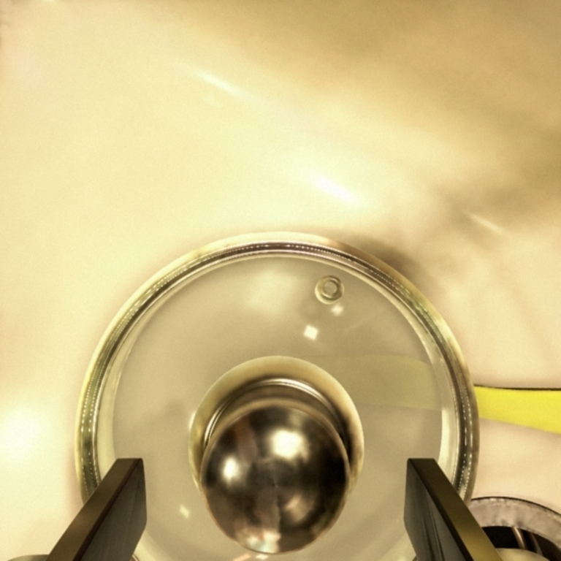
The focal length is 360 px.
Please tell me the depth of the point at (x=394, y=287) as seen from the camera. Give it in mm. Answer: 140
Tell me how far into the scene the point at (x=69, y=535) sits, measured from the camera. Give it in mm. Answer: 73
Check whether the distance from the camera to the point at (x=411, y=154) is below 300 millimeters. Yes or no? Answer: Yes
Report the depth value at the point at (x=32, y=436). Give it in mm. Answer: 151
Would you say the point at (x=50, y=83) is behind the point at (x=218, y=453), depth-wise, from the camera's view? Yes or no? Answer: Yes
